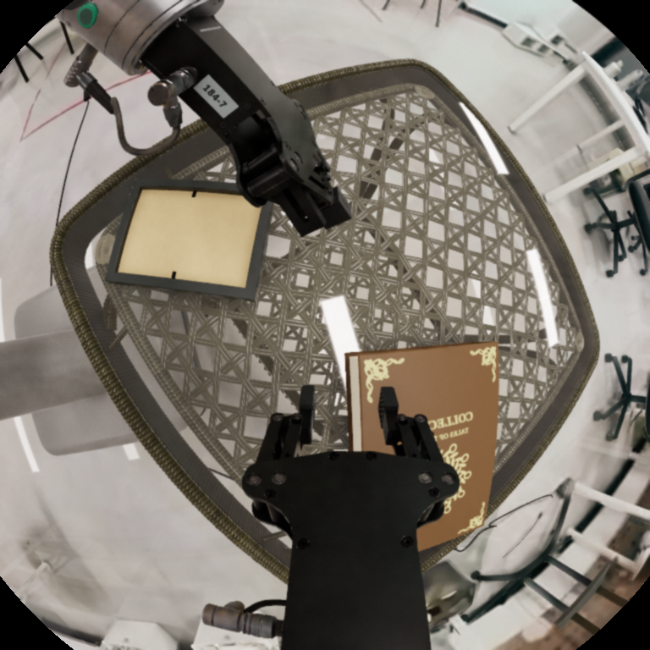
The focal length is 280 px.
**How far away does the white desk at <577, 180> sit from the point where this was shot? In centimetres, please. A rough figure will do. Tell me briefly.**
I'd say 92cm.

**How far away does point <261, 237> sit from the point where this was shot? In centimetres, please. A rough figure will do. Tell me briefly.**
I'd say 24cm.

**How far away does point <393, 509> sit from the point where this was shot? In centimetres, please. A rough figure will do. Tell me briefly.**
I'd say 9cm.

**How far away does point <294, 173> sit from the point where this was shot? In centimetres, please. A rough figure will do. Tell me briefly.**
I'd say 10cm.

